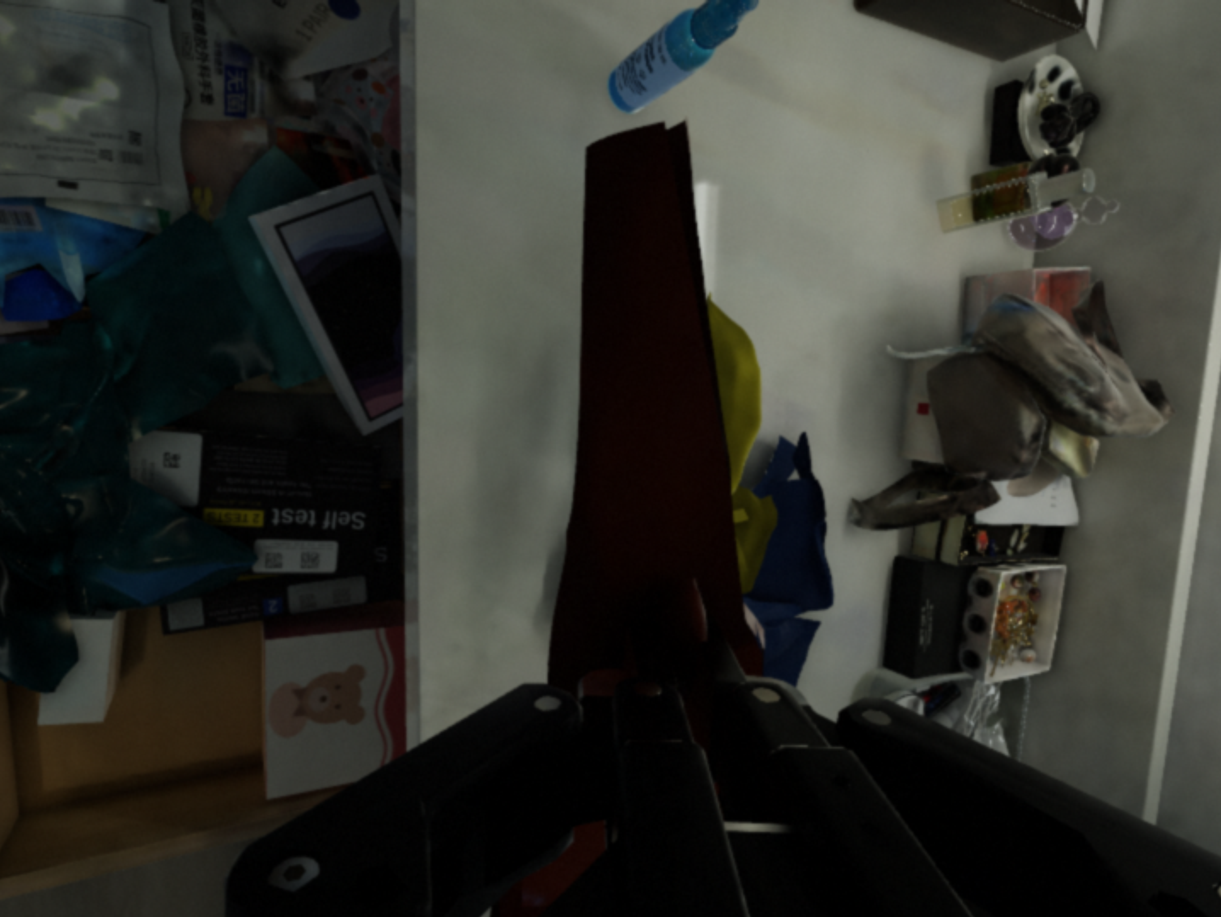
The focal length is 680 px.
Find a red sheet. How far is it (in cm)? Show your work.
Location: (645, 521)
Opposite edges: (655, 122), (655, 618)
Size in the image = 618 - 122 = 496 px
Real size ≈ 10.1 cm
Depth = focal length × real size / size in the image = 680 × 10.1 / 496 = 13.8 cm
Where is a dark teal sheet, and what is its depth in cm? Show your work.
Location: (31, 436)
Opposite edges: (9, 343), (169, 603)
Size in the image = √((169 - 9)² + (603 - 343)²) = 305 px
Real size ≈ 19.9 cm
Depth = focal length × real size / size in the image = 680 × 19.9 / 305 = 44.4 cm
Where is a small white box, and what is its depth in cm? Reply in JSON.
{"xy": [101, 679], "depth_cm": 47.0}
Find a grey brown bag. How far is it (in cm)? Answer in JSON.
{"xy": [1102, 395], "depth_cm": 48.3}
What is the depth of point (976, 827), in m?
0.103
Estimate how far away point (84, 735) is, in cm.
53.2
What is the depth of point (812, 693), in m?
0.622
